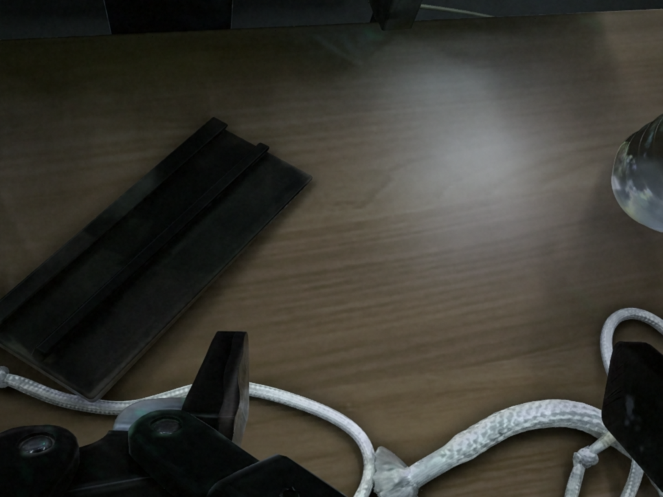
i need the depth for the point at 553,485
In centimeters, please. About 34.9 cm from the camera.
Let me know whether the thin white rope near 338,421 is farther from the camera than 20 cm. Yes.
Please report the distance between the lens and the point at 622,313. In centimeters, please. Somewhere near 37.7 cm.
camera to the thick white rope near 583,415 distance pls
In centimeters, please. Approximately 34.8 cm.
camera to the point at 479,124 longer than camera to the point at 19,224? Yes.
Estimate the camera's range to the point at 287,405. In centimeters, please. About 33.4 cm from the camera.
How far is the point at 559,303 from me, looking through this camera? In centimeters, please. The depth is 37.9 cm.
